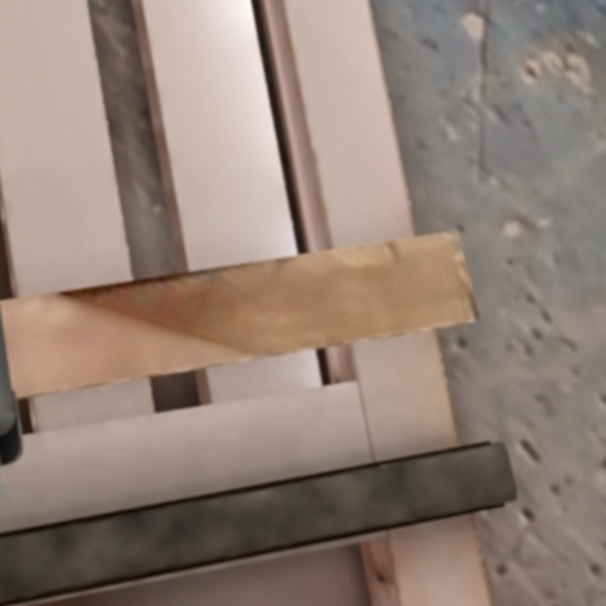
Range to point [439, 406]? Measure in inches.
Answer:
21.2
the depth at point [84, 194]? Measure in inches.
Answer:
20.3
What is the depth value of point [256, 123]? Measure in inches.
Answer:
21.2
Quick one: depth of point [32, 443]? Measure in inches.
Answer:
19.5
Compute the norm of the vector from point [84, 194] to point [302, 354]. Measure in inches.
Answer:
4.1
